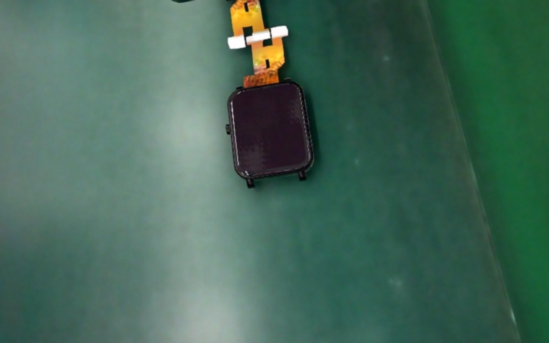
estimated depth of the black housing at (289,172): 150 millimeters
straight-line distance the spot at pixel (275,45) to the black housing at (289,172): 69 millimeters
sensor-to-spot at pixel (251,175) distance: 151 millimeters
the spot at pixel (272,106) z-depth: 156 millimeters
d(the spot at pixel (290,90), the spot at pixel (272,106)): 12 millimeters
camera-to-spot at pixel (241,176) distance: 151 millimeters
